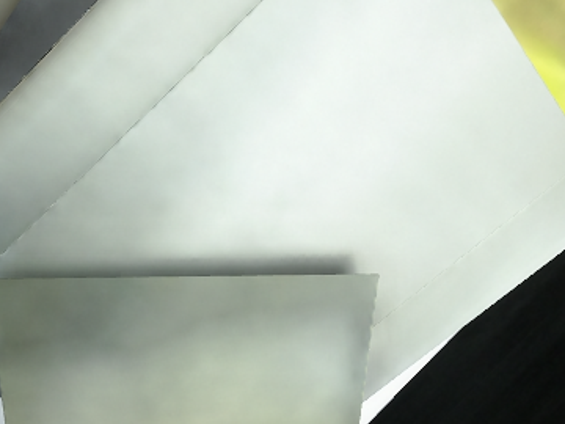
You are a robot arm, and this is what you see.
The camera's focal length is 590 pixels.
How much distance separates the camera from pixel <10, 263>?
0.116 metres
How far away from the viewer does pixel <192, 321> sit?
0.119 metres
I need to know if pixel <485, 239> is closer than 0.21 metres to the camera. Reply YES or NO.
YES
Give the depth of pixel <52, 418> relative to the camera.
0.118 metres
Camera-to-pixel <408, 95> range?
0.127 metres
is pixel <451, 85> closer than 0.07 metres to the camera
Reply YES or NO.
NO
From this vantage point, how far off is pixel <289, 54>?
0.118 metres
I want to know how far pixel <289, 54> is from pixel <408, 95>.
0.026 metres
